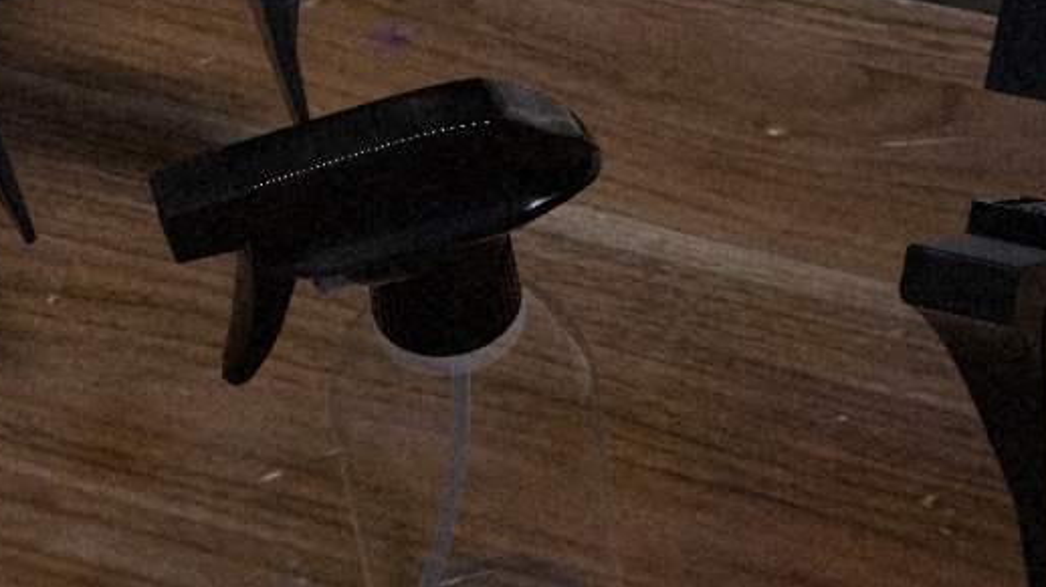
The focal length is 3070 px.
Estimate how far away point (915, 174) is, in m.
0.833
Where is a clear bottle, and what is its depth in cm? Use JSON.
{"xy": [461, 450], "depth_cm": 65.3}
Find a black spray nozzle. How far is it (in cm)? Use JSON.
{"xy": [445, 168], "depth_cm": 62.0}
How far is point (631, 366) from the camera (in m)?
0.800
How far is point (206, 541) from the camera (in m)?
0.781
